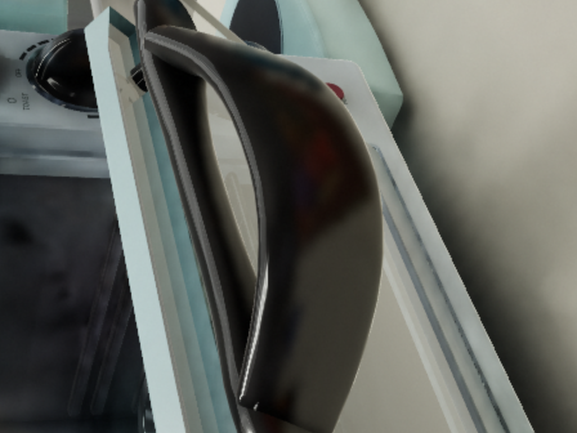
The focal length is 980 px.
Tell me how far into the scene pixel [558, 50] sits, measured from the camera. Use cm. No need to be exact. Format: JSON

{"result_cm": 33}

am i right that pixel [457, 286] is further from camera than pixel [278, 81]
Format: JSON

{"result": true}

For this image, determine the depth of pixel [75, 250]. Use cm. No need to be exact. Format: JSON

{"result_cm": 36}

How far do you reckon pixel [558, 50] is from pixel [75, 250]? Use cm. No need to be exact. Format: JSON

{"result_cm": 18}

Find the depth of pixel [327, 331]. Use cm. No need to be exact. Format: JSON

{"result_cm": 15}

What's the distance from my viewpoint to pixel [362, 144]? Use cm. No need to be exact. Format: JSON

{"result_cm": 17}

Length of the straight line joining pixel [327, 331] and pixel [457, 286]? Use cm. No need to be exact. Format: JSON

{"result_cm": 17}

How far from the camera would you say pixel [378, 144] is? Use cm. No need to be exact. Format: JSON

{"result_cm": 36}

